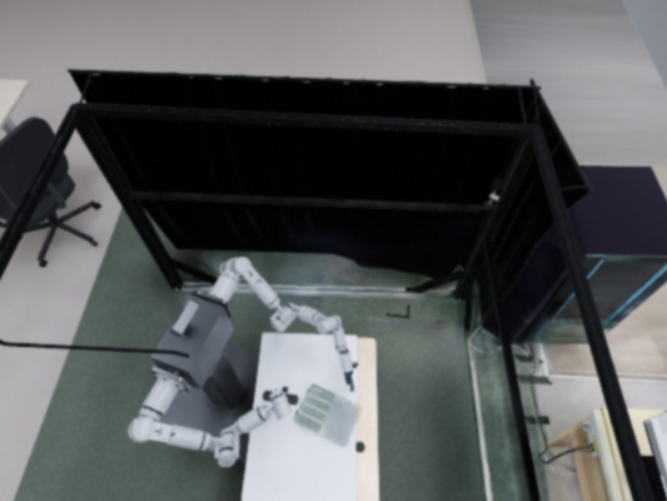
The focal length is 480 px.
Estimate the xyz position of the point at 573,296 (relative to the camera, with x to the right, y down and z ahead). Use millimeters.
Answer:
(1324, 252, 2579)

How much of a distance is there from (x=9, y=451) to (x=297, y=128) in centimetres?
253.7

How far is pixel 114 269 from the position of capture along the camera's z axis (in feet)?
11.710

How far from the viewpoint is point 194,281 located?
11.514ft

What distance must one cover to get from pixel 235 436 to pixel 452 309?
1.906 m

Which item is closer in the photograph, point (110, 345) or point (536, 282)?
point (536, 282)

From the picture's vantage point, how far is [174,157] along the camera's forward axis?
268.3 centimetres

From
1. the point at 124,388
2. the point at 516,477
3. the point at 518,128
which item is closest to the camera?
the point at 518,128

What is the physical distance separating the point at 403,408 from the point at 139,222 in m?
1.940

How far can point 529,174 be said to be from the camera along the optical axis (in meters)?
2.298

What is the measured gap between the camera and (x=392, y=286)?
3.469 meters

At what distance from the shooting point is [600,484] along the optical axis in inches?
88.39

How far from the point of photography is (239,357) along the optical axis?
2.886 meters

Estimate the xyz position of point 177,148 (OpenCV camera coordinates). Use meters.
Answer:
(-0.848, -0.554, 2.626)

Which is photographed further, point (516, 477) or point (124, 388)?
point (124, 388)

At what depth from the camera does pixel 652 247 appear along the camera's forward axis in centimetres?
226.8

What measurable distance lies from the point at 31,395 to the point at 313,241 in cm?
203.6

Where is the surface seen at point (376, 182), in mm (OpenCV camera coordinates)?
(245, -391, 2729)

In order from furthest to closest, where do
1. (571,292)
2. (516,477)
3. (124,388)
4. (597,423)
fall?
(124,388) → (516,477) → (571,292) → (597,423)

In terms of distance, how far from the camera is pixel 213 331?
2031 mm

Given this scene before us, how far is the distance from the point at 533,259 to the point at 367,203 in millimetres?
919

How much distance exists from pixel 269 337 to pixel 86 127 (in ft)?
4.293
